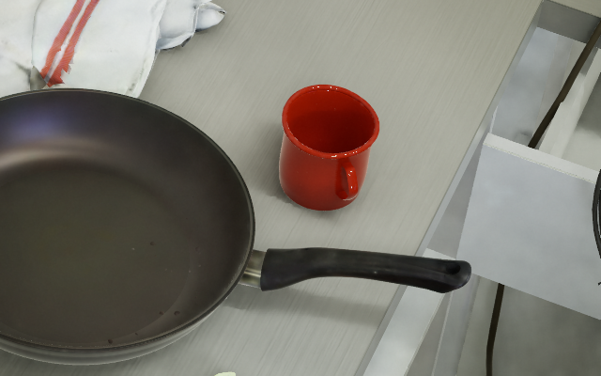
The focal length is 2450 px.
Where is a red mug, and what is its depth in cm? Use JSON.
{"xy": [325, 178], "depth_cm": 221.4}
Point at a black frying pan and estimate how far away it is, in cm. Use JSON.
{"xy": [127, 195], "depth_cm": 222.9}
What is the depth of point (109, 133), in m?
2.255
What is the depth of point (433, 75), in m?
2.393
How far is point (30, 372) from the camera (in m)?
2.084
